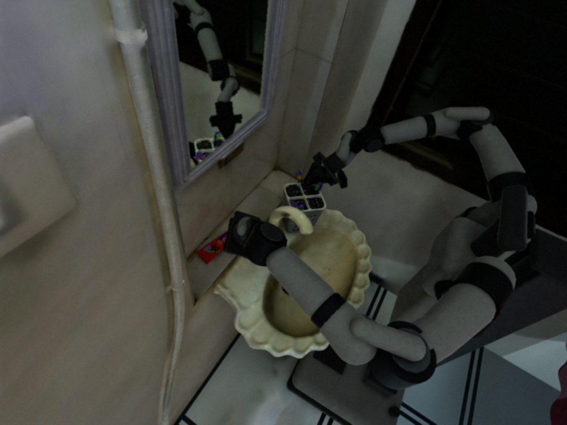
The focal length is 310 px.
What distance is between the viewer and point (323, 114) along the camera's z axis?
99.8 cm

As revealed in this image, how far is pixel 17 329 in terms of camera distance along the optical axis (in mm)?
353

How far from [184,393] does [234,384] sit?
0.32 meters

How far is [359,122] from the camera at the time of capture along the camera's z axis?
1.31 metres

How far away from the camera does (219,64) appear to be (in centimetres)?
57.7

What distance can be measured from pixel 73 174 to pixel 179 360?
81.6cm

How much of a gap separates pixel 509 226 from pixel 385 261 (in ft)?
3.95

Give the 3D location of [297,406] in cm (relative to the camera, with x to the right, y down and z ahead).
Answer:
(6.4, 91.2, 147.7)

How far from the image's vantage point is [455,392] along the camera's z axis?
1.62 m

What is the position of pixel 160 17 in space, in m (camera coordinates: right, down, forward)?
(-0.163, -0.259, 0.418)

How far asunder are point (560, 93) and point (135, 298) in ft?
4.39

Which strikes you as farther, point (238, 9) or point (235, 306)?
point (235, 306)

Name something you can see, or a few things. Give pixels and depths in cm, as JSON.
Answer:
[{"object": "cream tap", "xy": [302, 222], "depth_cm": 80.3}, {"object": "mirror", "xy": [231, 49], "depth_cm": 58.8}]

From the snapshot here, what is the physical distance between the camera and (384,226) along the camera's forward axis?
161.0 centimetres

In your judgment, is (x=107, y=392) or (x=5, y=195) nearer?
(x=5, y=195)

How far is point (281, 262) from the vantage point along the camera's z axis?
53.0 cm

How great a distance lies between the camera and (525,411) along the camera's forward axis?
63.34 inches

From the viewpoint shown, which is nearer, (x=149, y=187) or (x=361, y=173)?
(x=149, y=187)
